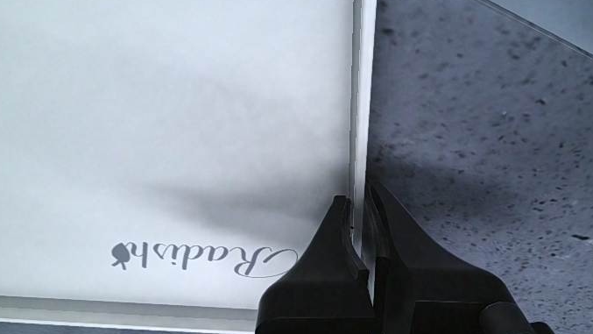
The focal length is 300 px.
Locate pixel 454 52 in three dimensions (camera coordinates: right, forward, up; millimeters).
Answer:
(51, 88, 36)

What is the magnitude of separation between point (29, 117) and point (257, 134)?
0.287 ft

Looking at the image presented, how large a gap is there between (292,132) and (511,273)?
132mm

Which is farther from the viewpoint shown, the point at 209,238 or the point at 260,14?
the point at 209,238

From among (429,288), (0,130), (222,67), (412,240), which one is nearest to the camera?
(429,288)

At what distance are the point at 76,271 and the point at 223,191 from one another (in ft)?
0.38

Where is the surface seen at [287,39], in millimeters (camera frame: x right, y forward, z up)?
(-1, 95, 39)

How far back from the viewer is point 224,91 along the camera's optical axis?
109 millimetres

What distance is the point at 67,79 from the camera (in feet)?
0.39

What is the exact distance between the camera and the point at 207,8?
95 mm

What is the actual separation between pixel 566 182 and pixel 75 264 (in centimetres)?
24.6

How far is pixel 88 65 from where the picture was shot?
0.371 feet

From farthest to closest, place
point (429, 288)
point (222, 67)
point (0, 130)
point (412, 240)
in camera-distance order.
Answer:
point (0, 130) → point (222, 67) → point (412, 240) → point (429, 288)

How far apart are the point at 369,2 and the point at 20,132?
0.14 m

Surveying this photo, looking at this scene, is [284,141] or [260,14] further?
[284,141]

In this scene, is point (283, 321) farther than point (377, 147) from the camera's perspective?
No

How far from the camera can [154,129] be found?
123mm

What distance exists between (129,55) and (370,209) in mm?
95

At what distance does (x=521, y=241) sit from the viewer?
0.12 metres

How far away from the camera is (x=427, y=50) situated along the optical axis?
90mm

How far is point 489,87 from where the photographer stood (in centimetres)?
9.1

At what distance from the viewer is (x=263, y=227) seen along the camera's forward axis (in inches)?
5.63

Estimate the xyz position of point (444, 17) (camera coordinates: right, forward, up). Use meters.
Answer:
(0.045, 0.084, 0.044)
